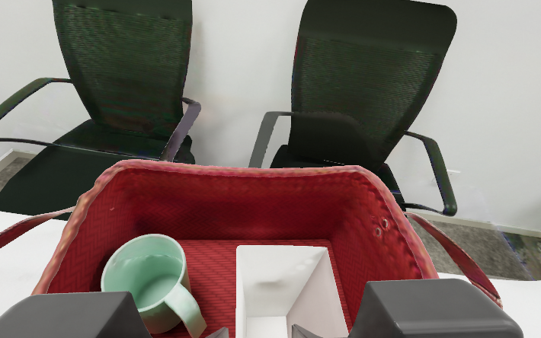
[INFO] distance camera to the green mug near (160, 297): 360 mm
[INFO] dist the surface at (270, 276) to the green mug near (160, 297): 181 mm
[INFO] foreground pick, the surface at (270, 276) vs the surface at (349, 283): the surface at (270, 276)
[INFO] depth reading for the surface at (418, 59): 779 mm
[INFO] the surface at (312, 291) distance from the surface at (173, 263): 192 mm
[INFO] depth of the surface at (261, 185): 356 mm
